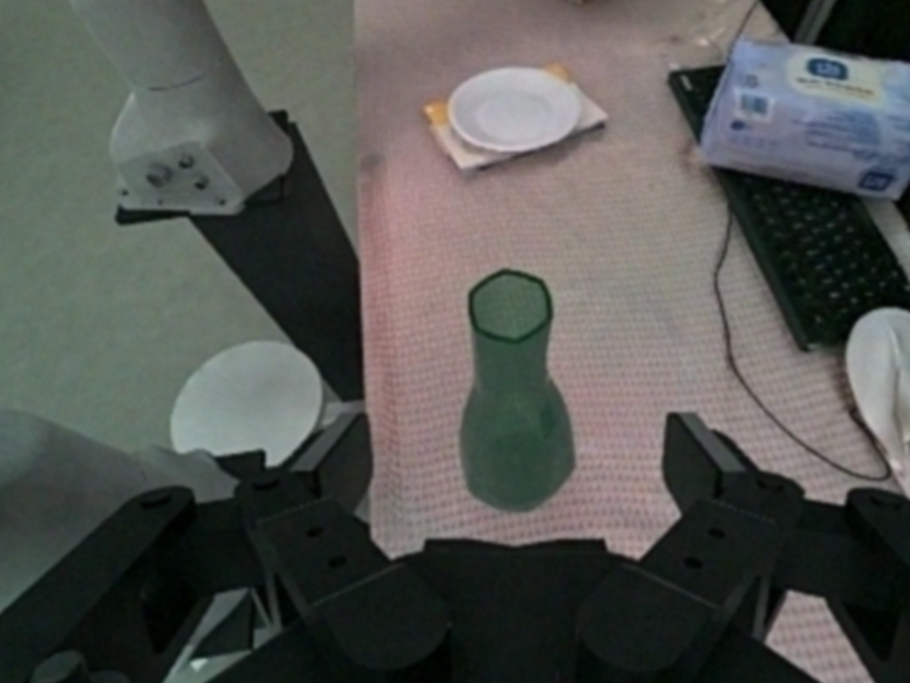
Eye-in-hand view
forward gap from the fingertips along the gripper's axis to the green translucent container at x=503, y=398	12.3 cm
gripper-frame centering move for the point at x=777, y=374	26.1 cm right, then 9.1 cm down
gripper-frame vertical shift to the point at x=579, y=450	15.2 cm down
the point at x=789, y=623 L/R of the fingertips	right
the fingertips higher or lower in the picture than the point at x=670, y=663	higher
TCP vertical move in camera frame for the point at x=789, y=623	down
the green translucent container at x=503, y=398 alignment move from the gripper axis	0.7 cm left, then 3.5 cm down
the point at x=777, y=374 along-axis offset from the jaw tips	35.1 cm
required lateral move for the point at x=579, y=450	right
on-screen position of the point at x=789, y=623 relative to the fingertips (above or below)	below
